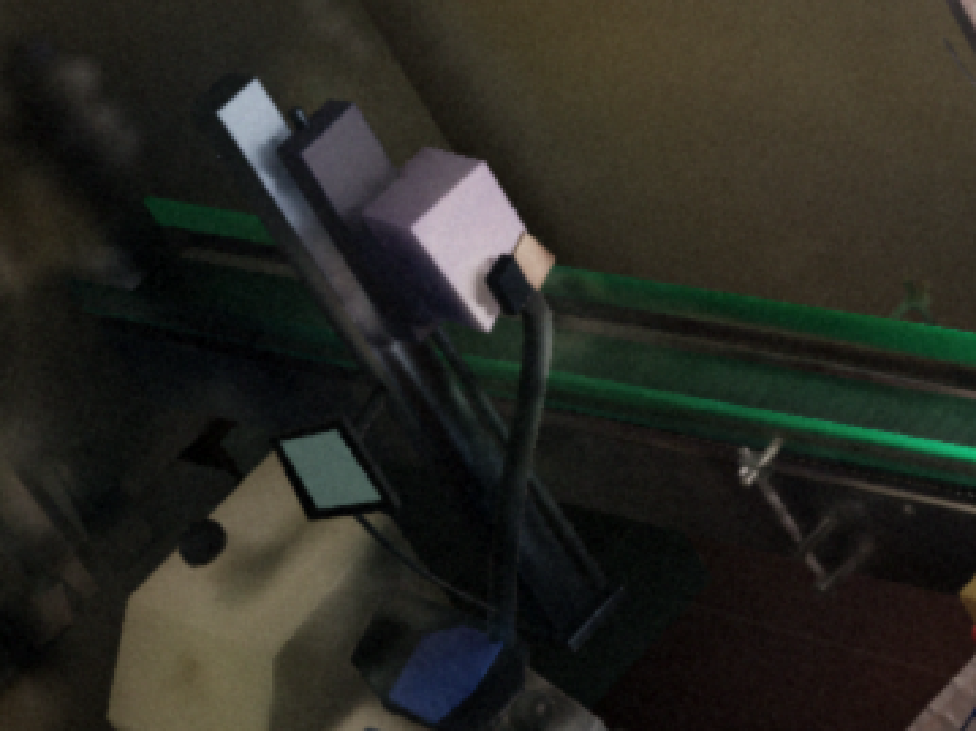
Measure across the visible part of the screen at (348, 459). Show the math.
Real span ≈ 12.6 cm
Edge pixels: (330, 419), (374, 513)
Span in pixels = √((374 − 330)² + (513 − 419)²) = 104 px
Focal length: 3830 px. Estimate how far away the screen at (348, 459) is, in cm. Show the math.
Depth = focal length × real span / span in pixels = 3830 × 12.6 / 104 = 464.0 cm
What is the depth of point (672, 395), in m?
4.690
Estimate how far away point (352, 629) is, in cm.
510.7
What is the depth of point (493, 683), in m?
4.740
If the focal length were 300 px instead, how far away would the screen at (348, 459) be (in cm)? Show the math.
Depth = focal length × real span / span in pixels = 300 × 12.6 / 104 = 36.3 cm
